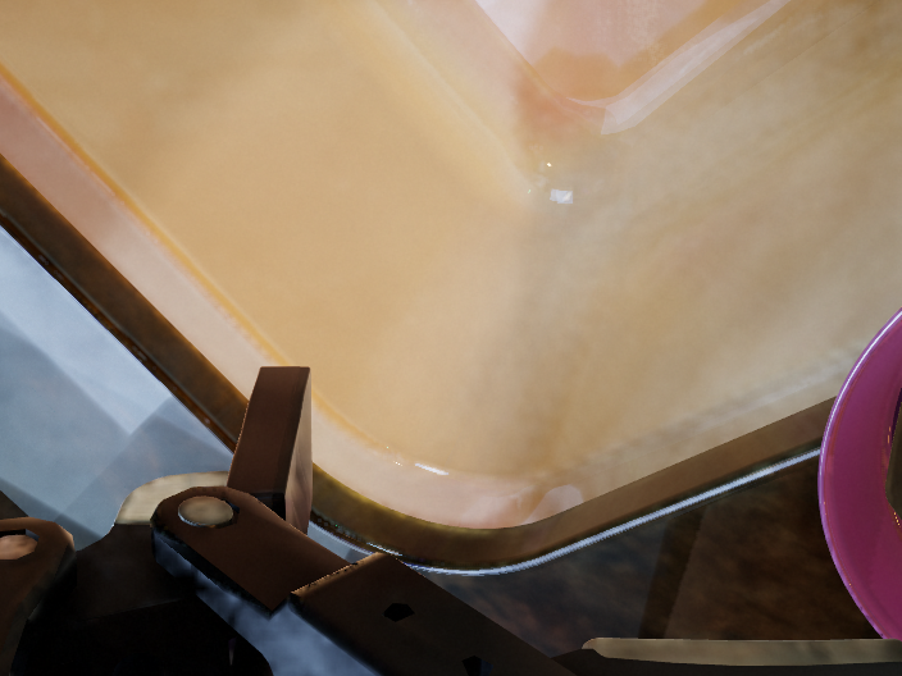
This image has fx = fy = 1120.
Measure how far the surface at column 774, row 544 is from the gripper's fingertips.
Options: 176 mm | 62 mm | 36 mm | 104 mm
176 mm
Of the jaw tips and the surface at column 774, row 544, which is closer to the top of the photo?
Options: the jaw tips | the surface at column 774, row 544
the jaw tips
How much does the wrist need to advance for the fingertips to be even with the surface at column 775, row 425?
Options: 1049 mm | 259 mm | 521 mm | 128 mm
128 mm
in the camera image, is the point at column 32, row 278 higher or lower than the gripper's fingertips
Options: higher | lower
higher
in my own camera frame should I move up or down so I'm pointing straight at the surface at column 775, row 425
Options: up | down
down
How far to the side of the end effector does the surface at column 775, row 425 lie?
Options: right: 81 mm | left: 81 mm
right: 81 mm
